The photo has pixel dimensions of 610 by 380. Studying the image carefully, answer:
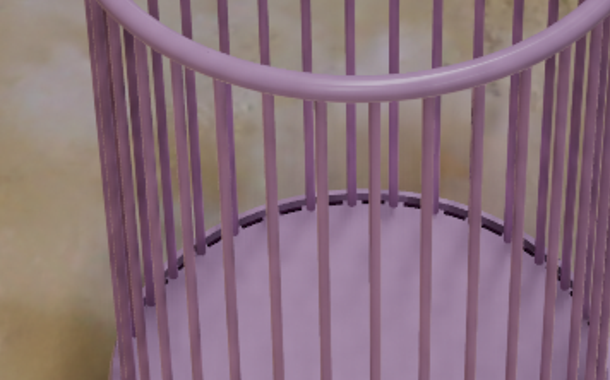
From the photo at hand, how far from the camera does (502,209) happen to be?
52.4 cm

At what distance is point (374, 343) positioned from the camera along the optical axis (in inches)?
17.17

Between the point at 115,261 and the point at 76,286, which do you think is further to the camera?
the point at 76,286

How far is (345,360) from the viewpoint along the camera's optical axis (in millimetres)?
498

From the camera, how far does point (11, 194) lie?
528mm

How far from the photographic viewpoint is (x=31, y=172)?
53.2cm

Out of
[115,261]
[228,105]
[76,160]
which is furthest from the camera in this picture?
[76,160]

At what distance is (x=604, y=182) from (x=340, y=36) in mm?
117

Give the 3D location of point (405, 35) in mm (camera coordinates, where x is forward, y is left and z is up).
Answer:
(553, -17, 26)

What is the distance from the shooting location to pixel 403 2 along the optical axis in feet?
1.83

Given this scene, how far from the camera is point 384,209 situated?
20.50 inches

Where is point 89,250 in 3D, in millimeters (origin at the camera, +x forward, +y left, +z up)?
(519, 34, -10)

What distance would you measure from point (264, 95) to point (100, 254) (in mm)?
118

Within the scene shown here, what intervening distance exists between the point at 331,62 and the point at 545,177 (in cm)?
6.4

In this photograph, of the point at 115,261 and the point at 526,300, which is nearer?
the point at 115,261

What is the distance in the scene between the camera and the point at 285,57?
21.65 inches

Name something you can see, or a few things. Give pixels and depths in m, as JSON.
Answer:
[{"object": "pink ribbed holder", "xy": [316, 356], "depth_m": 0.499}]
